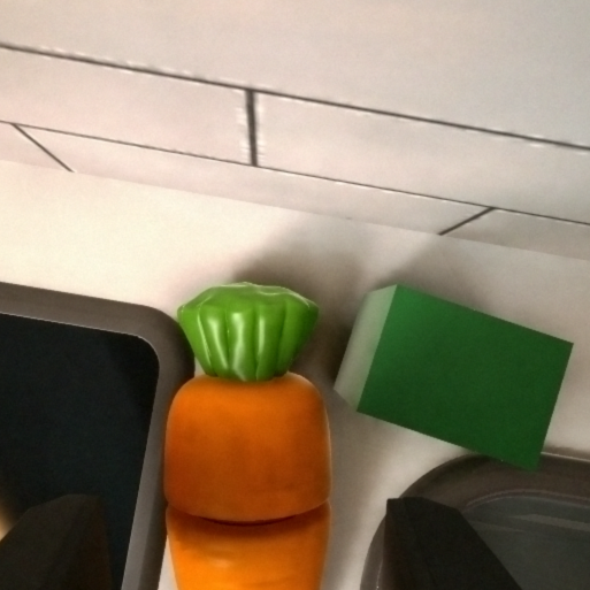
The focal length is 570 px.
Which is at less depth: the surface at [497, 78] or the green block at [411, 343]? The surface at [497, 78]
Depth-wise, which is further back, the surface at [401, 506] or the surface at [158, 475]? The surface at [158, 475]
How far into the scene is the surface at [199, 464], counting from the camera? Write numbers in words. One hundred twelve millimetres
